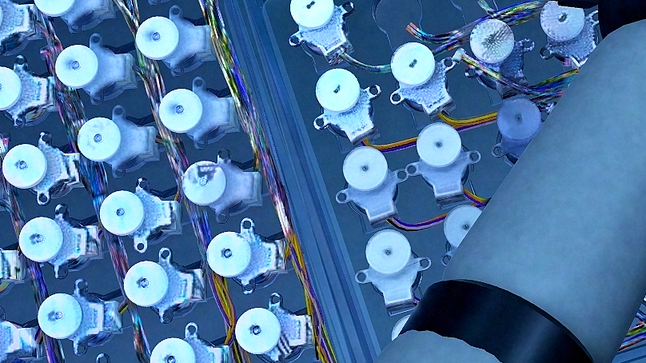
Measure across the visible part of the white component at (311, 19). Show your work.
Actual size ≈ 3.2 cm
Edge pixels: (290, 9), (347, 37)
Apparent size = √((347 - 290)² + (37 - 9)²) = 64 px
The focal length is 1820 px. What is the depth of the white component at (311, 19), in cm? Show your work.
Depth = focal length · actual size / apparent size = 1820 · 3.2 / 64 = 91.0 cm
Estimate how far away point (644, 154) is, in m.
0.586
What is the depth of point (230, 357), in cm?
89.0
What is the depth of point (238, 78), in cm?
91.8
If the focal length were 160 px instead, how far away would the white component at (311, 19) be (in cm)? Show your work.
Depth = focal length · actual size / apparent size = 160 · 3.2 / 64 = 8.0 cm
